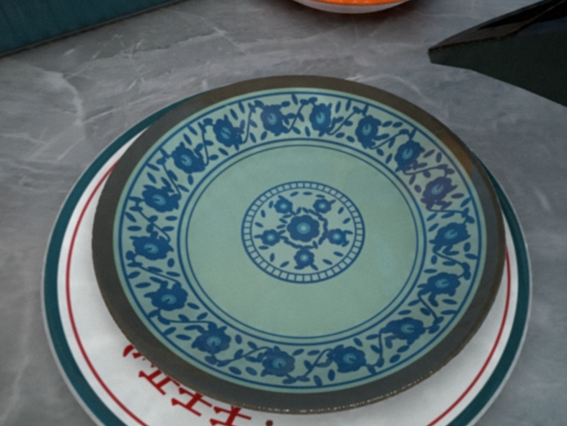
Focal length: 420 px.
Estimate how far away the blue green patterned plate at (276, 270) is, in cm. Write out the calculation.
Physical size: about 14.3 cm
Edges: (91, 245), (506, 245)
Size in the image = 506 - 91 = 415 px
Depth = focal length * physical size / size in the image = 420 * 14.3 / 415 = 14.5 cm
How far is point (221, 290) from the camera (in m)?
0.153
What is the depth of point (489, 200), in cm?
15.9
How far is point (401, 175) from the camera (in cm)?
18.4
